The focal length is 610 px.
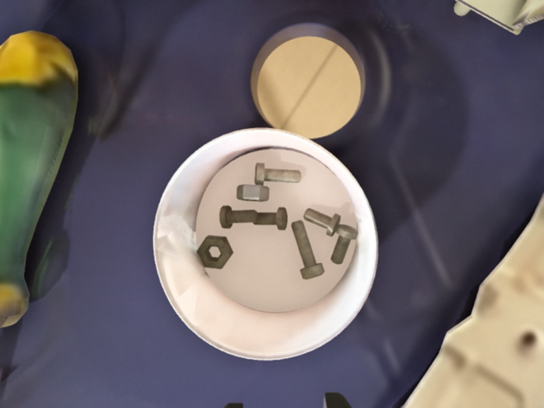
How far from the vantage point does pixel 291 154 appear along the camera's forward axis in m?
0.208

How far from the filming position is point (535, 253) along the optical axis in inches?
7.59

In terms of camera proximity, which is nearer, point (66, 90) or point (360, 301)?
point (360, 301)

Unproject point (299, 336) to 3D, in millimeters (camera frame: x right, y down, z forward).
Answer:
(8, 41, 186)

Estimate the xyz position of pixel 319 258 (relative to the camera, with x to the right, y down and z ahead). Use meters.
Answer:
(0.017, 0.019, 0.210)

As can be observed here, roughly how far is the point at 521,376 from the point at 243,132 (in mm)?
118

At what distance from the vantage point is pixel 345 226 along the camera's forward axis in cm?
20.6

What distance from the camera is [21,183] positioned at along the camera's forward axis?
198 millimetres

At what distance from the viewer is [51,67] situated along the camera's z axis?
19.4 cm

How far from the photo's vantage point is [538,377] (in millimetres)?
194

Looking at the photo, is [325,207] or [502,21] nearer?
[502,21]

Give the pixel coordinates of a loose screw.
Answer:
(340, 251)

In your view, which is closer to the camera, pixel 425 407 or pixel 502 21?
pixel 502 21

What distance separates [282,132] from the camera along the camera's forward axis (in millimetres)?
170

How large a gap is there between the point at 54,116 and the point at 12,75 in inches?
0.69

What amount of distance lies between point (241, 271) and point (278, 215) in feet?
0.083

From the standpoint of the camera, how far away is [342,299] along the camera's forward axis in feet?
0.624

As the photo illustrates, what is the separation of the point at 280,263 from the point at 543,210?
3.46 inches
